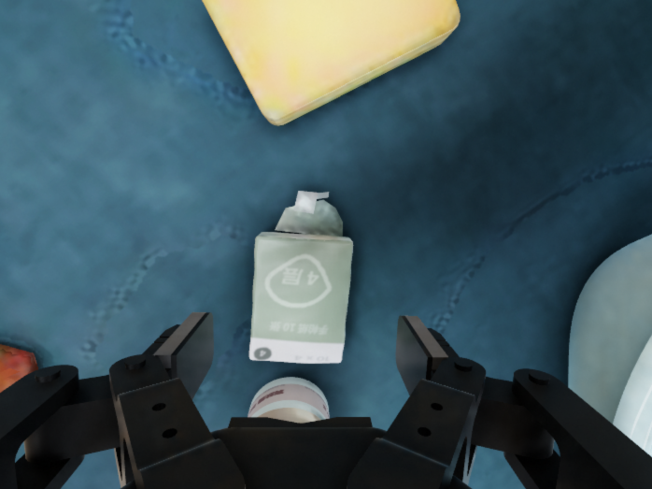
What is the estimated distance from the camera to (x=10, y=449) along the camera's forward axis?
7.3 centimetres

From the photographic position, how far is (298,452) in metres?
0.070

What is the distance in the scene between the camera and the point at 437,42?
19.0cm

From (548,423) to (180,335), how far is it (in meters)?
0.105

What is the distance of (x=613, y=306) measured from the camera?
188 millimetres

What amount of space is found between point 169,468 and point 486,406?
3.07 inches

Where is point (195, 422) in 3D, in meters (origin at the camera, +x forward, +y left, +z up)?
(0.069, 0.024, -0.033)

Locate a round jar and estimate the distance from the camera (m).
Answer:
[278,389], 0.225 m

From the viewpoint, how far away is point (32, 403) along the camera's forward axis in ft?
0.267

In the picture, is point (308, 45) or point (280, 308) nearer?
point (308, 45)

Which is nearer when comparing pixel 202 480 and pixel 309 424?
pixel 202 480

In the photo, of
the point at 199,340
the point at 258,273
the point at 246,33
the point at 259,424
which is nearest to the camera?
the point at 259,424

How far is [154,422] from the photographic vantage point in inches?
2.71

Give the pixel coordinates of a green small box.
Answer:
(309, 306)

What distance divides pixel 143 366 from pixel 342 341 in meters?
0.134

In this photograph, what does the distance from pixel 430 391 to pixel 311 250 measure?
132 mm

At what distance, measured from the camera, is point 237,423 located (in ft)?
0.261

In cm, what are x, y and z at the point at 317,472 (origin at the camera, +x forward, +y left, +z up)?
(6.6, 0.2, -4.1)

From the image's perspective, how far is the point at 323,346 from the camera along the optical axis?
0.709 feet
